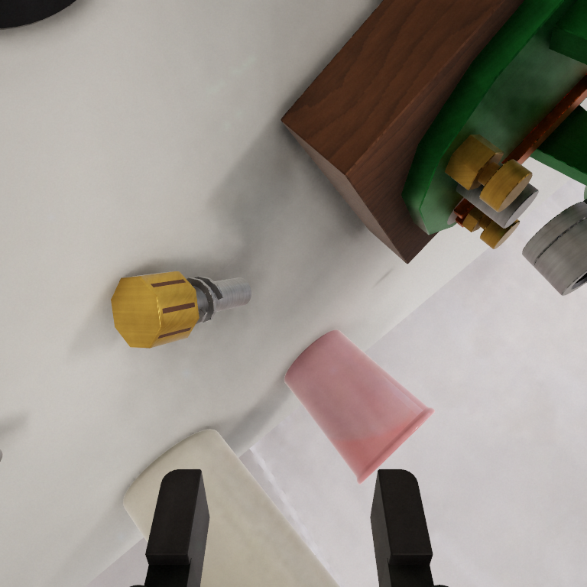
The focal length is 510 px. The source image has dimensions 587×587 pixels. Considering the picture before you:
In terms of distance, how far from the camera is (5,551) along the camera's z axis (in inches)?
8.87

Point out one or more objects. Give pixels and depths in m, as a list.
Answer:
- pivot screw (155, 304): 0.135 m
- pink drinking cup (366, 414): 0.306 m
- orange strip (523, 150): 0.191 m

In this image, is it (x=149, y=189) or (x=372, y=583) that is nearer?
(x=149, y=189)

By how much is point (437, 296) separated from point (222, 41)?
535mm

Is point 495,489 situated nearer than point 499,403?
Yes

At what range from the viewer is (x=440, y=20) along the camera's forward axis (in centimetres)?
12.6

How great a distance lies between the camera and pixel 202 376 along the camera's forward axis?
240mm

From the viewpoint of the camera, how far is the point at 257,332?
0.249 meters

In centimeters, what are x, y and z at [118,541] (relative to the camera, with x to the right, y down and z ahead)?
(-12.1, 17.1, 34.9)

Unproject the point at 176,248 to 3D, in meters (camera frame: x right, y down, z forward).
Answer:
(-0.035, -0.014, 0.152)

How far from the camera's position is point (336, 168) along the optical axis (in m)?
0.131

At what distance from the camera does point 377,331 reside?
45.9 cm

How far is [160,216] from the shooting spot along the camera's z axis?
0.136 meters

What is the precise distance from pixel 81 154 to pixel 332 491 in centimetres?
44.3

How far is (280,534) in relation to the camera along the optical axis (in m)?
0.269

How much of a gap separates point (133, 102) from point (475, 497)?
1.648 ft

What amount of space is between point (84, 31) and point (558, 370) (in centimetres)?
60.0

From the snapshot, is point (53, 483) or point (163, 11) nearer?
point (163, 11)
